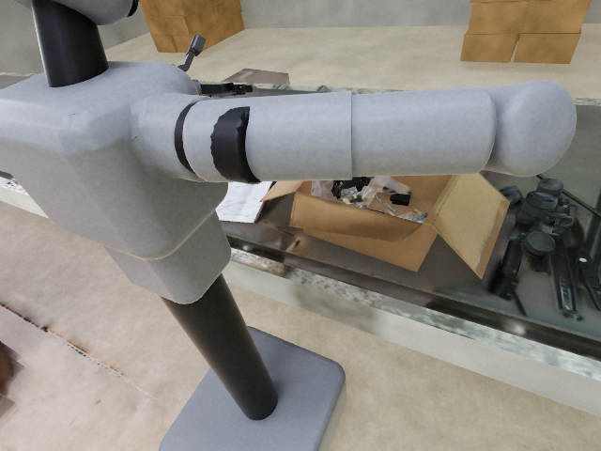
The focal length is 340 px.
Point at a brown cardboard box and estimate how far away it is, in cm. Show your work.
Location: (456, 219)
Edges: (293, 206), (500, 227)
Apparent span = √((500 - 293)² + (227 - 206)²) = 208 px
Actual span ≈ 43.8 cm
Distance from the camera = focal length × actual span / apparent span = 340 × 43.8 / 208 = 71.6 cm
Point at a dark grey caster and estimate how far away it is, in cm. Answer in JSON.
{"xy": [557, 223], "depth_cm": 67.9}
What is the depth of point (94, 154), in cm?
35.2
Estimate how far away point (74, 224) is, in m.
0.482
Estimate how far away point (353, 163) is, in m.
0.330
